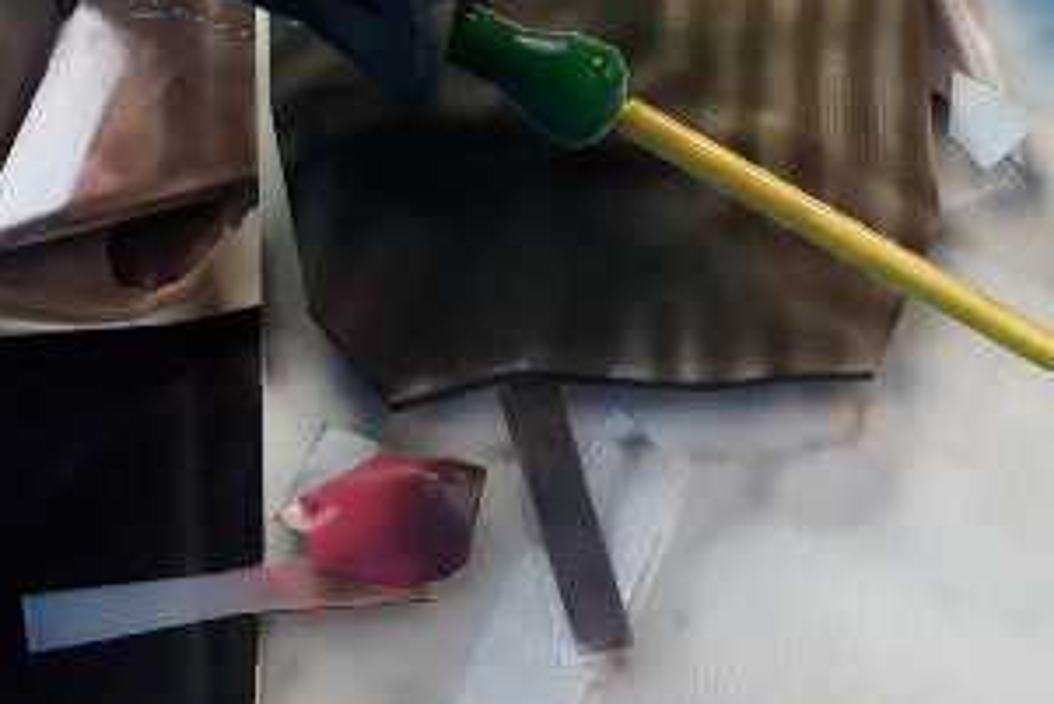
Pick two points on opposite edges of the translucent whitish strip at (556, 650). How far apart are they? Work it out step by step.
Actual size ≈ 2.1 cm
Endpoints: (500, 622), (594, 669)
Size in the image = √((594 - 500)² + (669 - 622)²) = 105 px
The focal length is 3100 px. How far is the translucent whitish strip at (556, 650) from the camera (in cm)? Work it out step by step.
Depth = focal length × actual size / size in the image = 3100 × 2.1 / 105 = 62.0 cm
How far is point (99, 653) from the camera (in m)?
0.758
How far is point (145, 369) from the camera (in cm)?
79.7
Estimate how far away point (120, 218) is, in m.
0.799
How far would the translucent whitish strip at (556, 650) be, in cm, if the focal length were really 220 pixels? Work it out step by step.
Depth = focal length × actual size / size in the image = 220 × 2.1 / 105 = 4.4 cm
